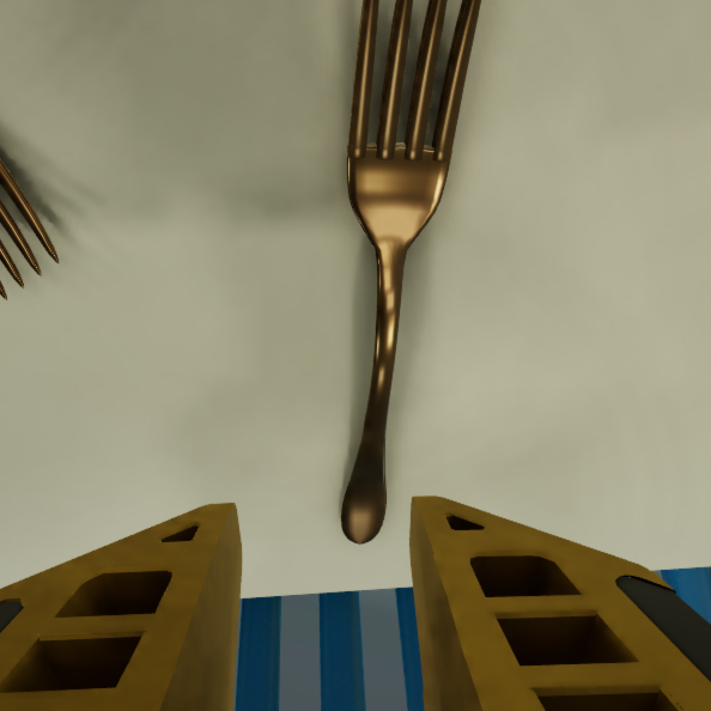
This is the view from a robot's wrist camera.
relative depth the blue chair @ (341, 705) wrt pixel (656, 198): 24.3cm
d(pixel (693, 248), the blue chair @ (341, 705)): 37.6cm
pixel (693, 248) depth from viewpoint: 16.3cm
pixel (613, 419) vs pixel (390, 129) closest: Pixel (390, 129)
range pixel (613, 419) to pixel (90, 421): 18.7cm
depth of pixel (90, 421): 19.5cm
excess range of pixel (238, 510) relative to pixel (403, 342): 4.7cm
